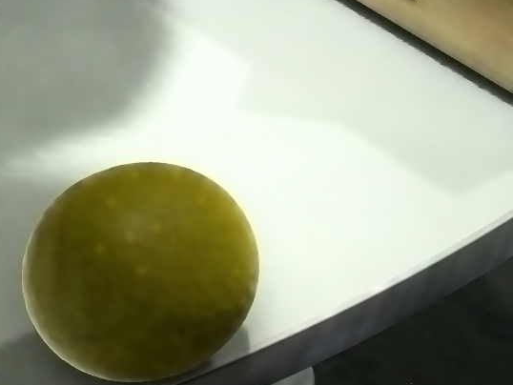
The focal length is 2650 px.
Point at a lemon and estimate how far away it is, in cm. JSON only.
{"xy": [188, 250], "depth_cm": 63.7}
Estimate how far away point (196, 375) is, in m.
0.67
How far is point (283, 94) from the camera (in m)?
0.77
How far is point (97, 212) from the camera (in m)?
0.64
